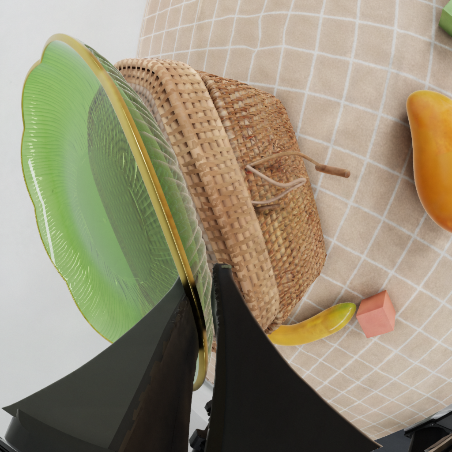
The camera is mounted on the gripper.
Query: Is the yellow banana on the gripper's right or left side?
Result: right
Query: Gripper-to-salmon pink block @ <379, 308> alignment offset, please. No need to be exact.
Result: 16 cm to the right and 10 cm down
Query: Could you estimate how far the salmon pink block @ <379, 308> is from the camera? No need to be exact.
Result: 18 cm
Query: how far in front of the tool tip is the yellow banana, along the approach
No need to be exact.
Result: 10 cm
